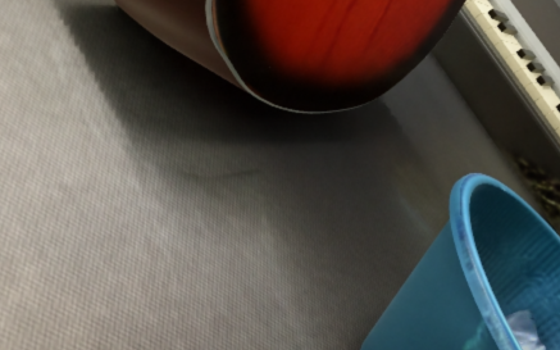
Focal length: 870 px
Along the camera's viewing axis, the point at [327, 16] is 0.608 metres out.
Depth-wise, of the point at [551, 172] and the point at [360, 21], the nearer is the point at [360, 21].
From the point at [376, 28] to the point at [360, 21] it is 0.033 metres.
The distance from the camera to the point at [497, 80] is 1.159 metres.
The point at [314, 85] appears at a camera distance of 0.649 metres.
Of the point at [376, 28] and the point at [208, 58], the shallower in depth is the point at [208, 58].
